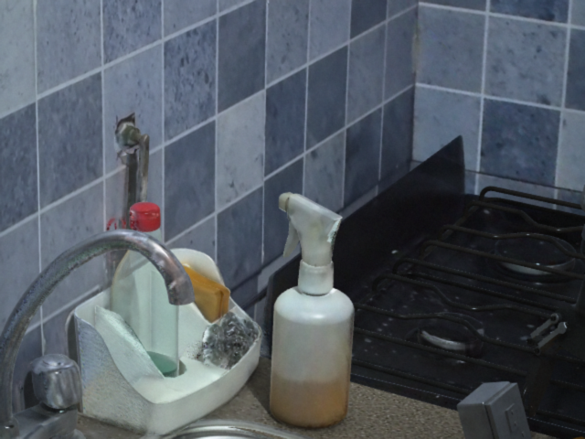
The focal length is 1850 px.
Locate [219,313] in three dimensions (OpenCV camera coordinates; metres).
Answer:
(-0.076, 0.098, 1.935)

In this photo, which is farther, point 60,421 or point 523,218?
point 523,218

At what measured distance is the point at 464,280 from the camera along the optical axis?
225.4 centimetres

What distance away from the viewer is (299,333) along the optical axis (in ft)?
5.859

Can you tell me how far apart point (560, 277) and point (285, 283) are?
1.349ft

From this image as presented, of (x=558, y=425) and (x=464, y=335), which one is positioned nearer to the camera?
(x=558, y=425)

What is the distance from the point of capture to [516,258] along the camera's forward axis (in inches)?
89.53

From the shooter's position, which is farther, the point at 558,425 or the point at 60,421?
the point at 558,425

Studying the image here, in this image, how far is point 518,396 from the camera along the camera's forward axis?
3.952 ft

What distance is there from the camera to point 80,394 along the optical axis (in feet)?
5.749

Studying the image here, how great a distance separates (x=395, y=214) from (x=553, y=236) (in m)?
0.241

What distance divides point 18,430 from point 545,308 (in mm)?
722

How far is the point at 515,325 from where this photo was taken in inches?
84.30

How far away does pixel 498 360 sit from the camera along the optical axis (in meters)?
2.056

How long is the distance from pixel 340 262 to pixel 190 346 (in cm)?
28.9

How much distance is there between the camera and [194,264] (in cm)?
196.4

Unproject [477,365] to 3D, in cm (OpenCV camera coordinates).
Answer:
(20.4, 16.1, 204.3)
